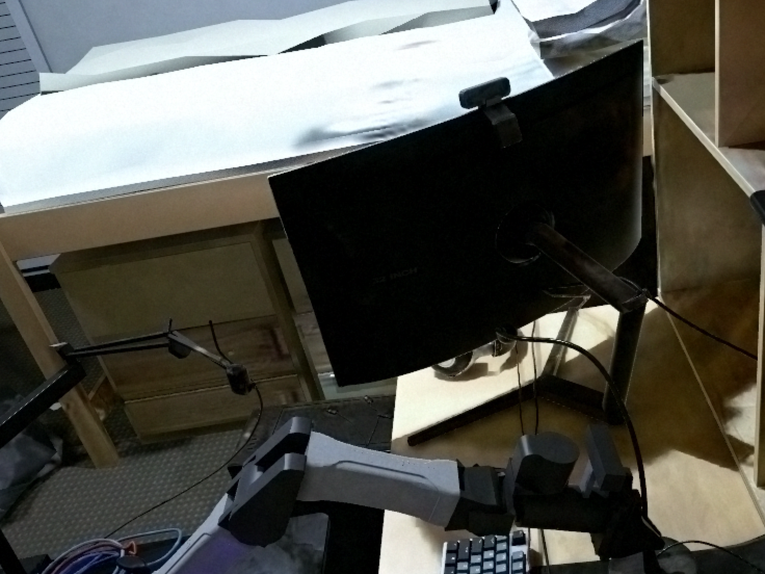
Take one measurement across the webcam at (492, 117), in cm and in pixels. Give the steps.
Actual size ≈ 10.4 cm
Edges: (481, 83), (503, 147)
Size in the image = √((503 − 481)² + (147 − 83)²) = 68 px
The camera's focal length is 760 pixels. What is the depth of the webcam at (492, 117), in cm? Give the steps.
Distance from the camera = focal length × actual size ÷ size in the image = 760 × 10.4 ÷ 68 = 116.2 cm
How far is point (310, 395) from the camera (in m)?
2.72
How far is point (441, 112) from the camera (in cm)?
217.6
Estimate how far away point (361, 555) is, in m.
2.04
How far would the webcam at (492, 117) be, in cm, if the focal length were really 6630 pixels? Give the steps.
Distance from the camera = focal length × actual size ÷ size in the image = 6630 × 10.4 ÷ 68 = 1014.0 cm
